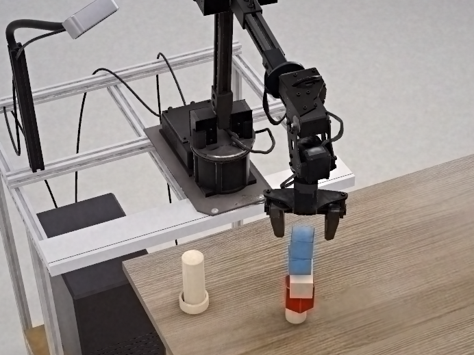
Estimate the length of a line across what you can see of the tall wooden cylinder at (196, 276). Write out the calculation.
Physical size ≈ 2.9 cm
Endpoints: (183, 277), (204, 276)
Size in the image = √((204 - 183)² + (277 - 276)²) = 21 px
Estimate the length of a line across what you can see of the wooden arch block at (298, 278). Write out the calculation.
Physical size ≈ 3.0 cm
Endpoints: (289, 278), (313, 278)
Size in the image = 313 - 289 = 24 px
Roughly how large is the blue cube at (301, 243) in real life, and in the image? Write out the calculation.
Physical size ≈ 4.1 cm
Endpoints: (301, 258), (303, 226)
Size in the image = √((303 - 301)² + (258 - 226)²) = 32 px
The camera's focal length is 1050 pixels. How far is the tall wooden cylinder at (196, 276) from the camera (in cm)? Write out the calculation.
Depth = focal length × physical size / size in the image = 1050 × 2.9 / 21 = 145.0 cm
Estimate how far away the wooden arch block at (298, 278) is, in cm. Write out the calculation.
Depth = focal length × physical size / size in the image = 1050 × 3.0 / 24 = 131.2 cm
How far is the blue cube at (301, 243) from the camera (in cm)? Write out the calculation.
Depth = focal length × physical size / size in the image = 1050 × 4.1 / 32 = 134.5 cm
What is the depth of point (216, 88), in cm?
152.5
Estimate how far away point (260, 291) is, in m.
1.477
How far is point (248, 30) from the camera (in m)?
1.318
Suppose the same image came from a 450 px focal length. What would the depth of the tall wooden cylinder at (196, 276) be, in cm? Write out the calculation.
Depth = focal length × physical size / size in the image = 450 × 2.9 / 21 = 62.1 cm
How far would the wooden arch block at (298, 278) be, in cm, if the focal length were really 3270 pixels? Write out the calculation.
Depth = focal length × physical size / size in the image = 3270 × 3.0 / 24 = 408.8 cm
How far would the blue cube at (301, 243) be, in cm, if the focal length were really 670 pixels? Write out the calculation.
Depth = focal length × physical size / size in the image = 670 × 4.1 / 32 = 85.8 cm
